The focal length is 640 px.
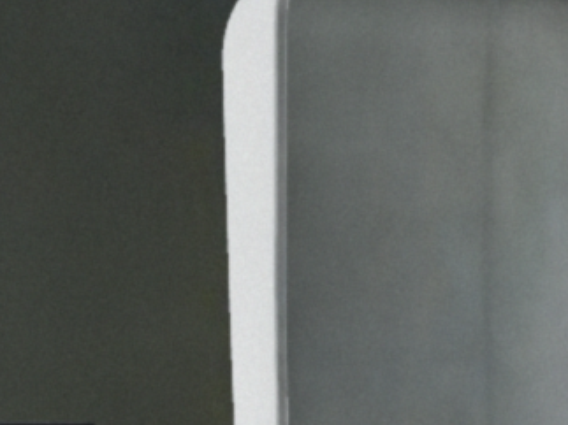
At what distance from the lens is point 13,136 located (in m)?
0.74

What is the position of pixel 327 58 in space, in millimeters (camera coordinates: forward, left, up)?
(229, -18, 57)

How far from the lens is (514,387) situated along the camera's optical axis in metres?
0.28

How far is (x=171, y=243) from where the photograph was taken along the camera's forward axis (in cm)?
75.8

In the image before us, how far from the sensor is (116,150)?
739 millimetres

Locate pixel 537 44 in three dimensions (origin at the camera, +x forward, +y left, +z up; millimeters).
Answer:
(261, -112, 74)

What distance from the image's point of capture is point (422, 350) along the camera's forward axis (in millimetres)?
262

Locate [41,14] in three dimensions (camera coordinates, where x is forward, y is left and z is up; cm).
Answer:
(71.4, 25.5, 21.7)

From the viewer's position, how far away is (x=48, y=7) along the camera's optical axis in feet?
2.34

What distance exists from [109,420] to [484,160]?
656 mm

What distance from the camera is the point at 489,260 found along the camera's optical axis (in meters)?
0.27

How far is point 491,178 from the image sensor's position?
0.26 m

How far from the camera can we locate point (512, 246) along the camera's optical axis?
27.2 cm
